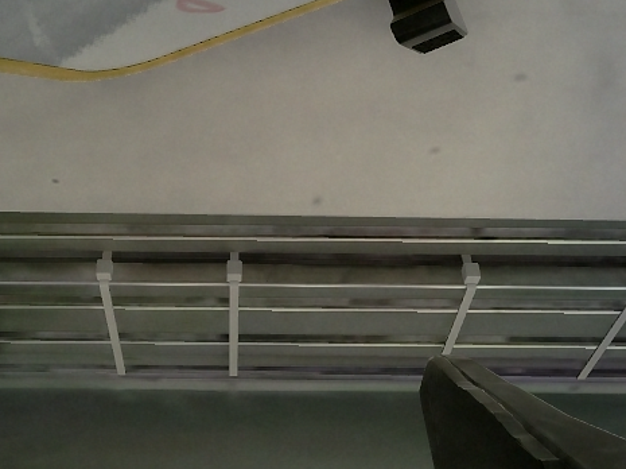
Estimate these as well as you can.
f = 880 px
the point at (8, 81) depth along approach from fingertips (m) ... 0.128
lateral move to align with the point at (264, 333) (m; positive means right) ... 0.025
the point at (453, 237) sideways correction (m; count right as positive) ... 0.101
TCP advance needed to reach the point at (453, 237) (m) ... 0.154
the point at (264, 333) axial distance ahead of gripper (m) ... 0.148
